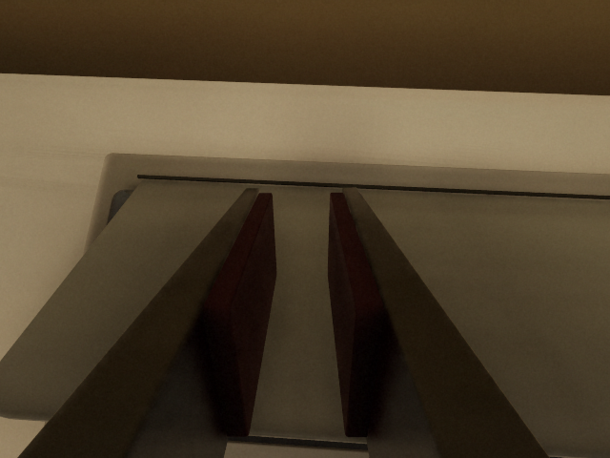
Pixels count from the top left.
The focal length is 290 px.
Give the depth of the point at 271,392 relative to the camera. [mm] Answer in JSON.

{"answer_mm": 81}

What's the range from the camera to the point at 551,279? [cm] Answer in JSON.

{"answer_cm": 11.1}

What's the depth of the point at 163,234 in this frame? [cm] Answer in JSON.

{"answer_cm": 12.4}

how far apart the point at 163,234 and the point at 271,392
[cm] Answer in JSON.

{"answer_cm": 8.0}

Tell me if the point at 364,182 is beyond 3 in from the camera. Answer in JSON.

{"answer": true}

